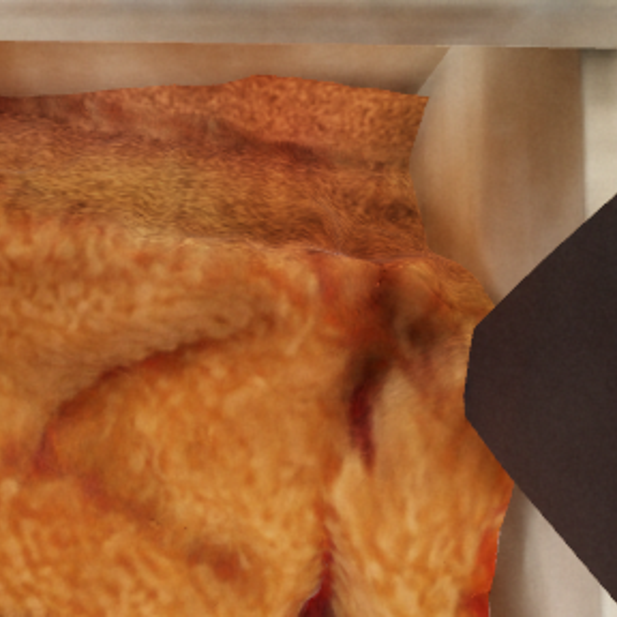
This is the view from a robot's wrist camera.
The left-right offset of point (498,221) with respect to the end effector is 48 millimeters to the right.
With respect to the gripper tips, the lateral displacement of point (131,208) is 7 millimeters to the left.
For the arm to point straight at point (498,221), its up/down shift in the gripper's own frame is 14 millimeters up.
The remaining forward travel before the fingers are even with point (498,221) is 23 millimeters.
